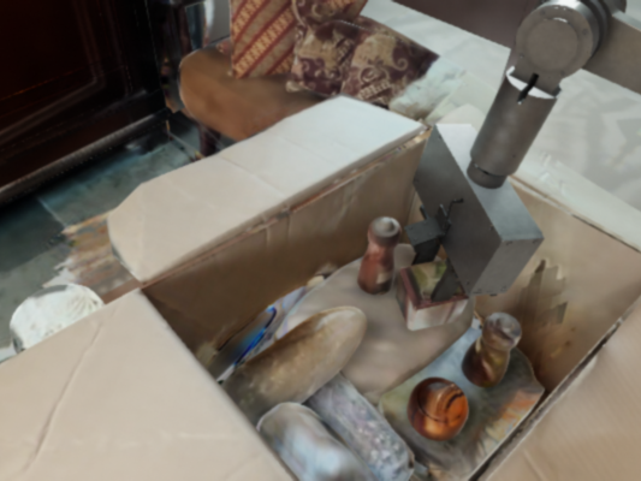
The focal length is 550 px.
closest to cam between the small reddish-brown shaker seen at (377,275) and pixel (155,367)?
Pixel (155,367).

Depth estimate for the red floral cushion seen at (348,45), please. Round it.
Roughly 124 cm.

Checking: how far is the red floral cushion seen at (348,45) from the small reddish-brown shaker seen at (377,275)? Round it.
Roughly 72 cm.

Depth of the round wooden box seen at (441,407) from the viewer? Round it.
Roughly 62 cm.

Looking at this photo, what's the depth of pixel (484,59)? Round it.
Roughly 230 cm.

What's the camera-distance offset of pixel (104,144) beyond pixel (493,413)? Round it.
Roughly 90 cm.

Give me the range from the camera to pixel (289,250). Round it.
Roughly 64 cm.

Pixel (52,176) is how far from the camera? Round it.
Roughly 148 cm.

